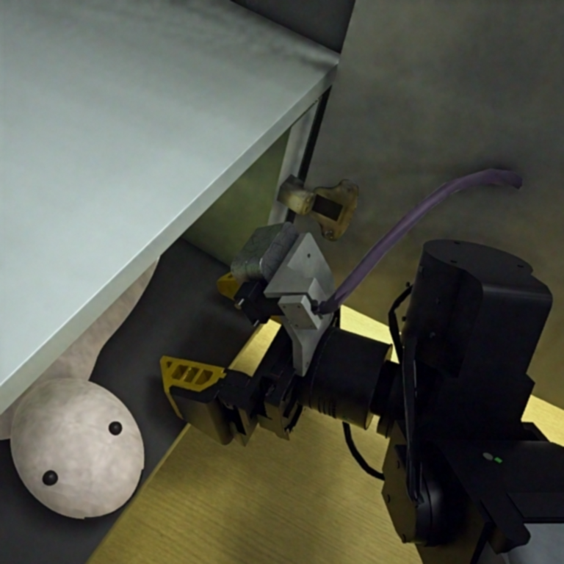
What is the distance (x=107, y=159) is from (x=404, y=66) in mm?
153

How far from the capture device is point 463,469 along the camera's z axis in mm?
201

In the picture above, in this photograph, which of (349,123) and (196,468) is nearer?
(349,123)

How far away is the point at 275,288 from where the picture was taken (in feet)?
0.794

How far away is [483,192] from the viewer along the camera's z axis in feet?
0.889

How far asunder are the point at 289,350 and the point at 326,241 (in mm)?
107

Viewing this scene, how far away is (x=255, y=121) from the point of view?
8.94 inches

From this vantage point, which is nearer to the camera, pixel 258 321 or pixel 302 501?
pixel 258 321

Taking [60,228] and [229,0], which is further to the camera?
[229,0]

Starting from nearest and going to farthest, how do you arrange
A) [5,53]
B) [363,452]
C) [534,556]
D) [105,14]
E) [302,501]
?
[534,556], [5,53], [105,14], [302,501], [363,452]

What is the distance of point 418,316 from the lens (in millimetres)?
255

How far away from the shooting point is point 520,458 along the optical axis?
21.2cm

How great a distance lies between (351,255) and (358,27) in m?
0.166

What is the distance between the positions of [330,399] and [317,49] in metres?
0.207

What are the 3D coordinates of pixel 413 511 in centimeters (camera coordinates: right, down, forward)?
(5.7, 10.0, 20.3)

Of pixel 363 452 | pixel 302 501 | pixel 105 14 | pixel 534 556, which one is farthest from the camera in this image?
pixel 363 452

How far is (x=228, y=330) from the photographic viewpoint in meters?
0.384

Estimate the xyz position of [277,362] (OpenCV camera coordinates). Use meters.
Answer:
(-0.002, 0.049, 0.283)

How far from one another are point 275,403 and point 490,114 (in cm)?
19.1

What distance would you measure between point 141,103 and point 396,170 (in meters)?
0.151

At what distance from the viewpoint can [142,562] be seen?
40.1 centimetres

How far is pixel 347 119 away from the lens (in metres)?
0.273

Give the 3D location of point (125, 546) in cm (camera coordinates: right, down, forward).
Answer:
(-13.6, 22.9, 40.6)
